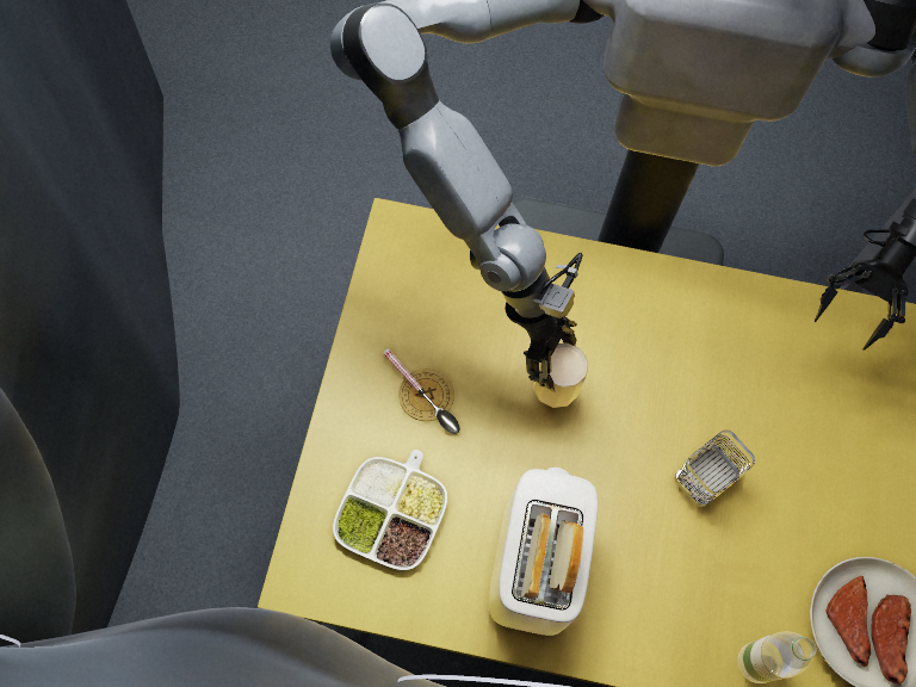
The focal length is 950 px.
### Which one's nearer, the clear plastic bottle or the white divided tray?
clear plastic bottle

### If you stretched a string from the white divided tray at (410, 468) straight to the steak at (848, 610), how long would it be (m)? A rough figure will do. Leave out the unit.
0.8

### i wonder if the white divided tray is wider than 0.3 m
no

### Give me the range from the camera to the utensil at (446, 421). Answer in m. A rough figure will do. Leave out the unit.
1.7

